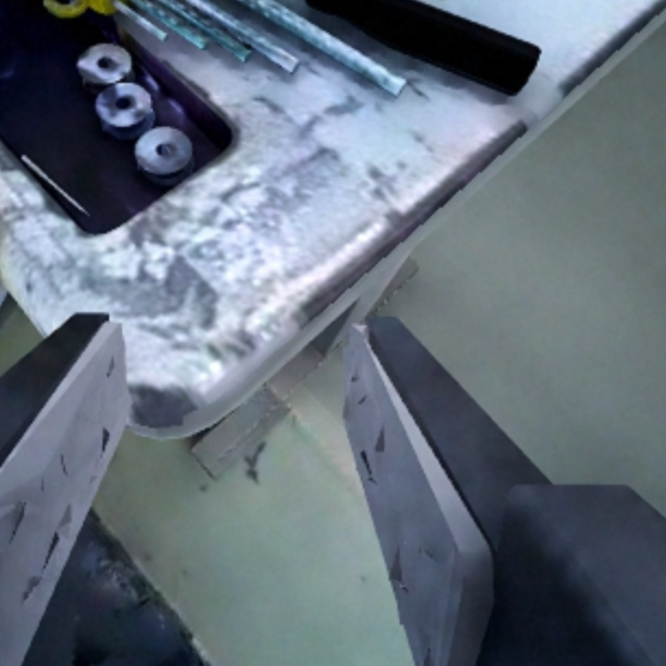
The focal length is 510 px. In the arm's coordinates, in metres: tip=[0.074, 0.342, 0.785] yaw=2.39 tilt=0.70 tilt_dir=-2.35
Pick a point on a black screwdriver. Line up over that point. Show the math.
Black screwdriver: pixel (477, 46)
Spot straight below the gripper: (238, 488)
Offset right in the image ≈ 0.087 m
Offset up in the image ≈ 0.141 m
Image right, in the arm's axes = (cos(yaw), sin(yaw)) = (cos(2.39), sin(2.39)) = (-0.731, 0.683)
Image up, in the arm's axes = (-sin(yaw), cos(yaw)) = (-0.683, -0.731)
Move = offset right × image right + offset up × image up = 0.087 × (-0.731, 0.683) + 0.141 × (-0.683, -0.731) = (-0.160, -0.044) m
Goal = tip + move = (0.074, 0.342) + (-0.160, -0.044) = (-0.086, 0.298) m
Distance to move = √((-0.160)² + (-0.044)²) = 0.166 m
Lined up before the move (within 0.02 m)? 0.166 ≥ 0.02, so no
